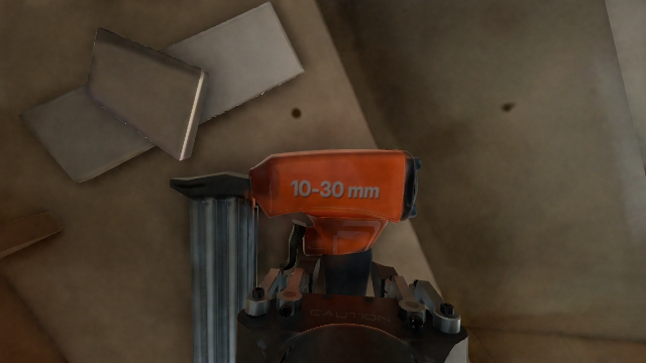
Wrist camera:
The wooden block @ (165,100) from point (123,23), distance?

about 3.0 inches

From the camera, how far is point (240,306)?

about 7.9 inches

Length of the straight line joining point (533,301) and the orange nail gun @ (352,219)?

about 11.9 inches

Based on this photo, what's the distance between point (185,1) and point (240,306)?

about 9.0 inches

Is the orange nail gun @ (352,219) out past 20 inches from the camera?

nope

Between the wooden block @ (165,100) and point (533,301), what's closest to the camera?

the wooden block @ (165,100)

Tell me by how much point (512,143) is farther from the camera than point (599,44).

about 2.3 inches

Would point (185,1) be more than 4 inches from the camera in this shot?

yep

